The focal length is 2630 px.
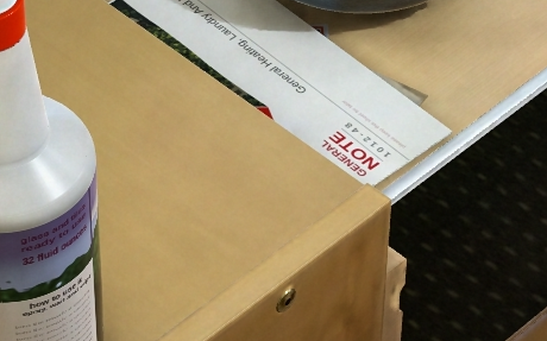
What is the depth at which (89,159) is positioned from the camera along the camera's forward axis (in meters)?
1.23

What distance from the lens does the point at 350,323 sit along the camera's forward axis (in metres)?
1.45

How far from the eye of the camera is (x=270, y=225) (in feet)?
4.59

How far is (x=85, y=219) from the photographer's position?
123.4 cm

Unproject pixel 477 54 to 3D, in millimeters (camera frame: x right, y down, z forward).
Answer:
(120, -69, 1546)

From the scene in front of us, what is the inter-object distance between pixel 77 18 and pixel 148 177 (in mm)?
133

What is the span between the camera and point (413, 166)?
1.48 m

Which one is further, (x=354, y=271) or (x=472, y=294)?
(x=472, y=294)

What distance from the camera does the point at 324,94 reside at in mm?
1514

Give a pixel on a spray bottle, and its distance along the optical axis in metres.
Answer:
(5, 226), 1.203 metres

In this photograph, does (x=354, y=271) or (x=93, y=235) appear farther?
(x=354, y=271)

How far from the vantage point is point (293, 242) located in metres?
1.39

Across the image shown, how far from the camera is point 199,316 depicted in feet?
4.43

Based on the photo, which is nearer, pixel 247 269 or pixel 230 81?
pixel 247 269

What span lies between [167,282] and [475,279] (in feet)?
3.27

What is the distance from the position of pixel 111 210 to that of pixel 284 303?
0.354 feet

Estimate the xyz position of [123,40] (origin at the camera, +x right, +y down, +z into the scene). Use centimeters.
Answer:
(-8.6, -7.4, 149.7)

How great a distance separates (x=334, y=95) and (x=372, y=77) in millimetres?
27
